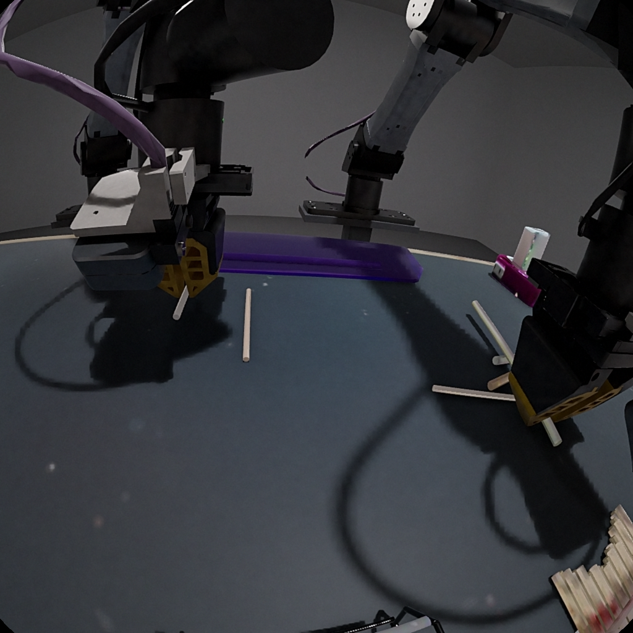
Would you say the thin wooden stick at column 498, row 395 lies more than 400 millimetres from where the camera is?
no
Which of the spot at column 602, row 308 and the loose wooden stick at column 504, row 350 is at the greater distance from the camera?
the loose wooden stick at column 504, row 350
Give me the range from the camera to the spot at column 136, row 240.
108 millimetres
Does the spot at column 356, row 251 appear deeper in the image than the spot at column 616, row 272?
yes
